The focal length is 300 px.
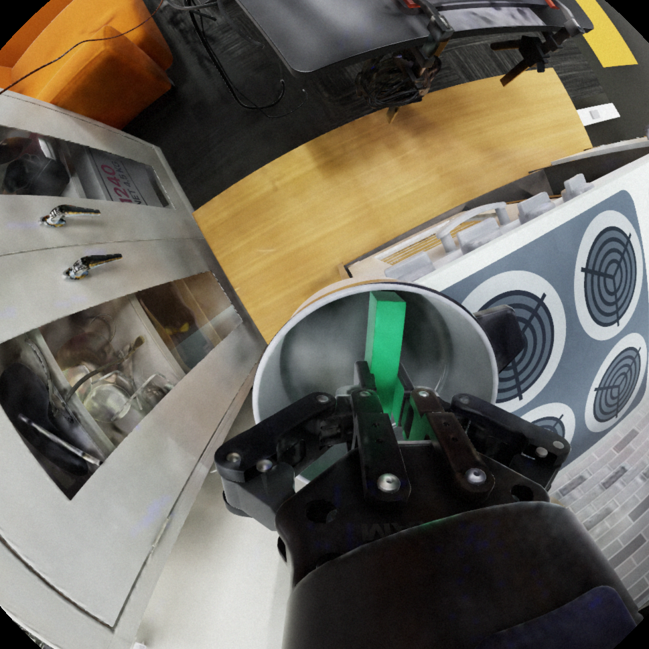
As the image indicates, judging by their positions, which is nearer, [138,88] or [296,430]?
[296,430]

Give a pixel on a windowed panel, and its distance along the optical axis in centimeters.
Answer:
(104, 186), 50.0 centimeters

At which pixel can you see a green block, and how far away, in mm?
[385,339], 144 mm

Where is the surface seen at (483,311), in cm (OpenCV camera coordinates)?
(7.6, -0.7, 12.7)

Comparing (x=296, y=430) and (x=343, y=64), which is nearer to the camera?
(x=296, y=430)

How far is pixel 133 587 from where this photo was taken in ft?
0.624

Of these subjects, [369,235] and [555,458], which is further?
[369,235]

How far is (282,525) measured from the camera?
61 mm

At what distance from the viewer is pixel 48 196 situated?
1.064ft

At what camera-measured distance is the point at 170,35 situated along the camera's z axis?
71.5 centimetres

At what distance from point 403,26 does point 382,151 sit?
41.3 centimetres

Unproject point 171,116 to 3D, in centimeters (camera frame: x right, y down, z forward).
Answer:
(-59.8, -81.2, 84.5)

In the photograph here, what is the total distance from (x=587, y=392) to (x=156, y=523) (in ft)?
1.713

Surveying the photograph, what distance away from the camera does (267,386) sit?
15.4cm

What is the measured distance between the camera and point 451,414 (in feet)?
0.334

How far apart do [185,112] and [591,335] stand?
4.276 ft

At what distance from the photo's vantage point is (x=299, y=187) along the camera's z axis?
0.645m

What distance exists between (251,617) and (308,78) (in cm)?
66.3

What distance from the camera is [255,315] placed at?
0.734 meters
